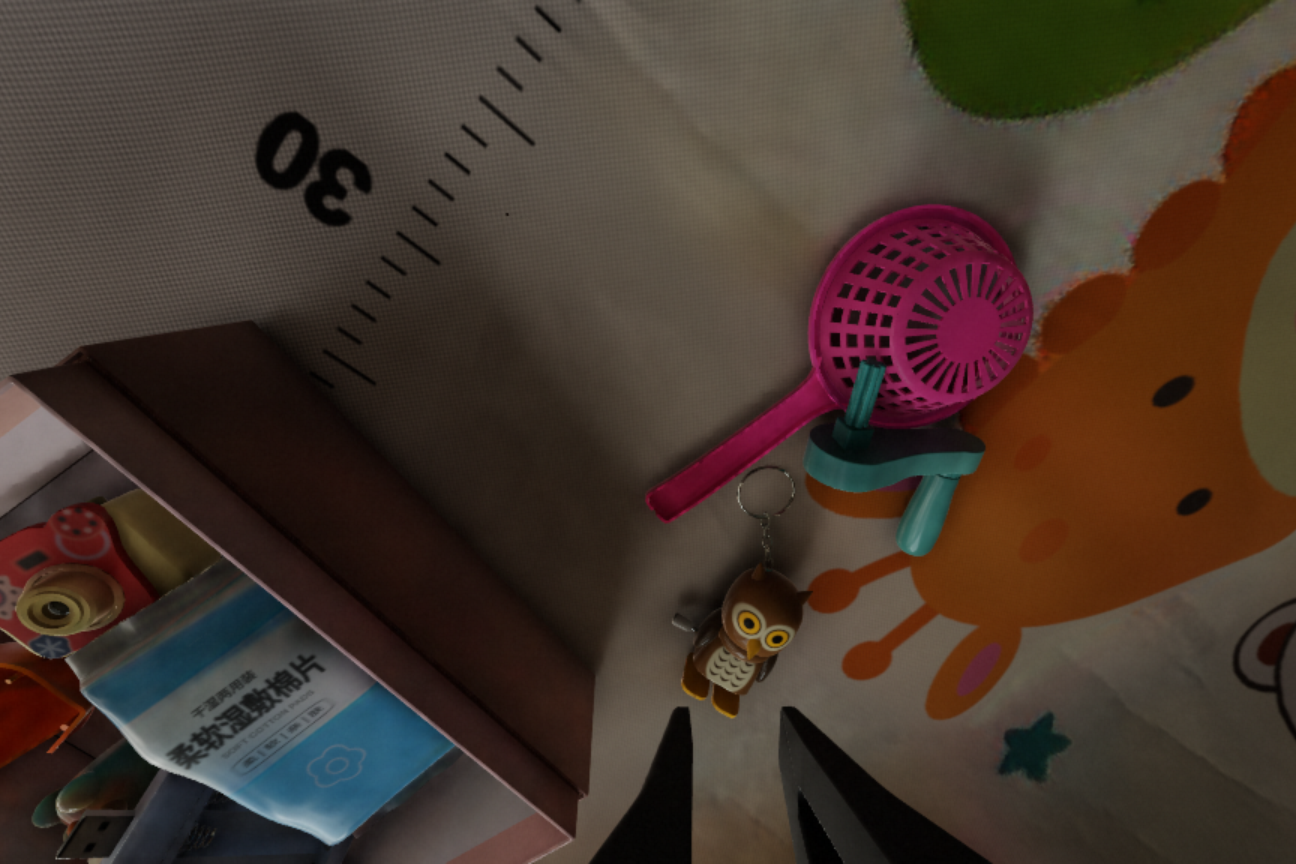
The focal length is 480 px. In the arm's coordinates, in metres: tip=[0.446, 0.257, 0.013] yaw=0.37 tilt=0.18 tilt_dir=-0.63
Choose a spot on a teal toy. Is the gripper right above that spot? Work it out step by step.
Teal toy: pixel (840, 456)
Where the gripper would land: (678, 506)
Error right in the picture ~ 0.052 m
Error up in the picture ~ 0.034 m
Picture right, in the arm's axes = (cos(yaw), sin(yaw)) = (cos(0.37), sin(0.37)) = (0.932, 0.362)
Picture up, in the arm's axes = (-sin(yaw), cos(yaw)) = (-0.362, 0.932)
Move = error right * picture right + error up * picture up = 0.052 * (0.932, 0.362) + 0.034 * (-0.362, 0.932) = (0.036, 0.051) m
Target = tip + move = (0.446, 0.257) + (0.036, 0.051) = (0.482, 0.308) m
Length of the move = sqrt(0.036**2 + 0.051**2) = 0.062 m
Lined up (within 0.02 m)? 0.062 >= 0.02, so no
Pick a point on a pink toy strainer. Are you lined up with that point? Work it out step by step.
Pink toy strainer: pixel (977, 326)
Where the gripper would land: (678, 506)
Error right in the picture ~ 0.090 m
Error up in the picture ~ 0.078 m
Picture right, in the arm's axes = (cos(yaw), sin(yaw)) = (cos(0.37), sin(0.37)) = (0.932, 0.362)
Picture up, in the arm's axes = (-sin(yaw), cos(yaw)) = (-0.362, 0.932)
Move = error right * picture right + error up * picture up = 0.090 * (0.932, 0.362) + 0.078 * (-0.362, 0.932) = (0.056, 0.105) m
Target = tip + move = (0.446, 0.257) + (0.056, 0.105) = (0.502, 0.362) m
Length of the move = sqrt(0.056**2 + 0.105**2) = 0.119 m
Lined up (within 0.02 m)? 0.119 >= 0.02, so no
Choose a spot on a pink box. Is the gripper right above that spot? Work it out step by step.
Pink box: pixel (300, 483)
Where the gripper would land: (678, 506)
Error right in the picture ~ -0.119 m
Error up in the picture ~ 0.034 m
Picture right, in the arm's axes = (cos(yaw), sin(yaw)) = (cos(0.37), sin(0.37)) = (0.932, 0.362)
Picture up, in the arm's axes = (-sin(yaw), cos(yaw)) = (-0.362, 0.932)
Move = error right * picture right + error up * picture up = -0.119 * (0.932, 0.362) + 0.034 * (-0.362, 0.932) = (-0.123, -0.011) m
Target = tip + move = (0.446, 0.257) + (-0.123, -0.011) = (0.323, 0.246) m
Length of the move = sqrt((-0.123)**2 + (-0.011)**2) = 0.123 m
Lined up (within 0.02 m)? 0.123 >= 0.02, so no
